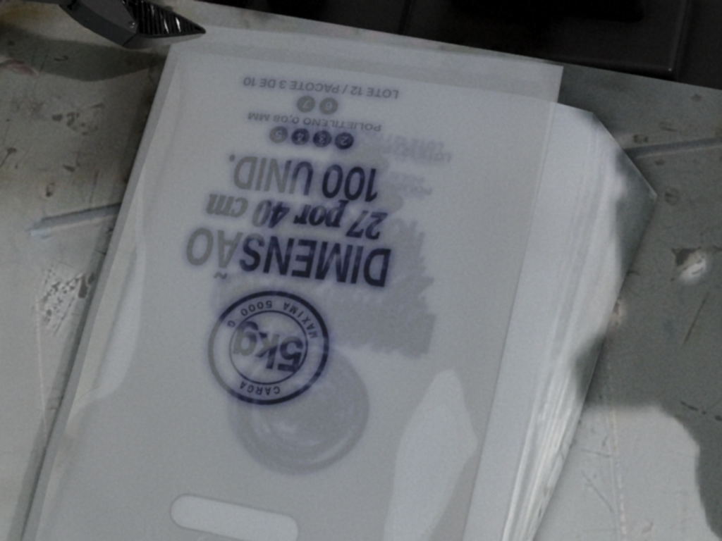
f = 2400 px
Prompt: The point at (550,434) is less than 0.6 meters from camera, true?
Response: no

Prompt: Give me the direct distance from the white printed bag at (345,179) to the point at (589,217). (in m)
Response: around 0.16 meters

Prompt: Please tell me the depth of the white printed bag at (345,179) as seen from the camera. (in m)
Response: around 1.57 meters

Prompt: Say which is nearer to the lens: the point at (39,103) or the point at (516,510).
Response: the point at (516,510)

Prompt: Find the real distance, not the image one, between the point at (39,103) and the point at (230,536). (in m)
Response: around 0.38 meters

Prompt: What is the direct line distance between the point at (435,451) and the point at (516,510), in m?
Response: around 0.06 meters

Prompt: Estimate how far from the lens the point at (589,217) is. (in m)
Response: around 1.55 meters

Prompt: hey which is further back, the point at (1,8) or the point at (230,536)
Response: the point at (1,8)

